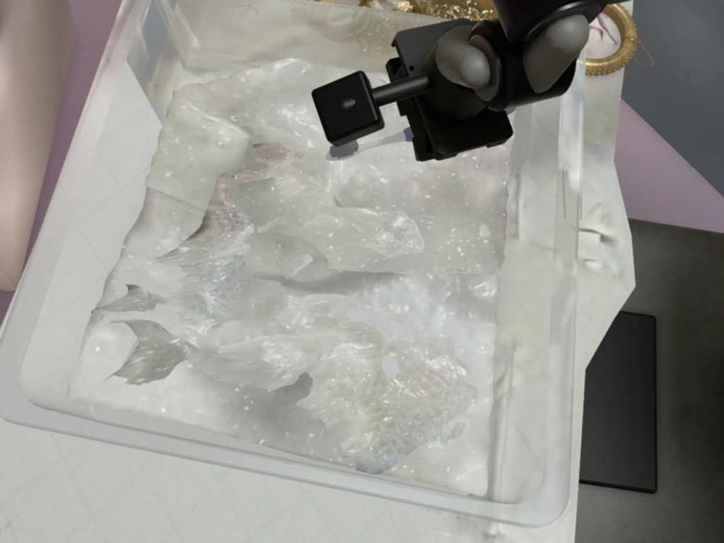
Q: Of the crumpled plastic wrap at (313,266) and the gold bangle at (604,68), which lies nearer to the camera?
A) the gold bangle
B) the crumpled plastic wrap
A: B)
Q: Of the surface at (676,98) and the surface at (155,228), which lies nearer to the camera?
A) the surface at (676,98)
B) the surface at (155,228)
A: B)
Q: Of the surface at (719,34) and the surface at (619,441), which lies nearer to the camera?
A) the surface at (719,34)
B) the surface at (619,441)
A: B)
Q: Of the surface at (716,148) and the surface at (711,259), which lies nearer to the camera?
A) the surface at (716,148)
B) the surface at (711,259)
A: B)
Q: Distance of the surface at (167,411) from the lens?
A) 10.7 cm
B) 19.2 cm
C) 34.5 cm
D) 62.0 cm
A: D)
